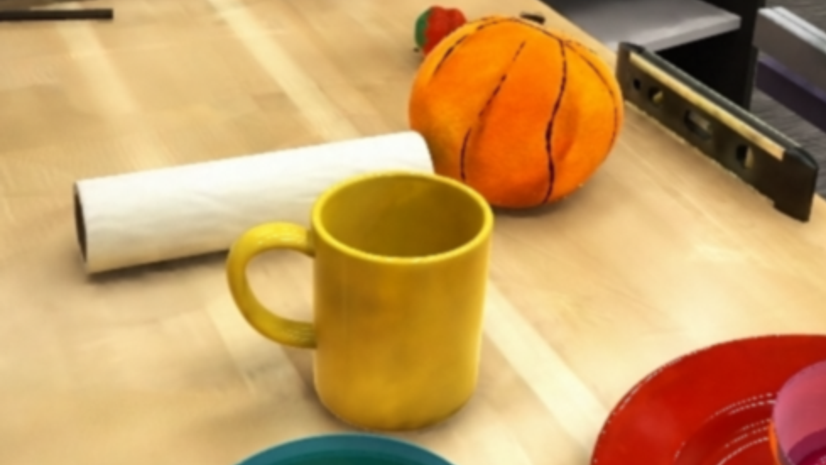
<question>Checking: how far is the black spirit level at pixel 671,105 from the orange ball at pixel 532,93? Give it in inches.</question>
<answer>7.3 inches</answer>
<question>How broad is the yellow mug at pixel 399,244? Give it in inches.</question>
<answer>4.8 inches</answer>
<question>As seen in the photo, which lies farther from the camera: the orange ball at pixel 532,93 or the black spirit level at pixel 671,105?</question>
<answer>the black spirit level</answer>
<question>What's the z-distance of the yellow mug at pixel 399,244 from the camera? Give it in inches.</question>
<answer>26.1 inches</answer>
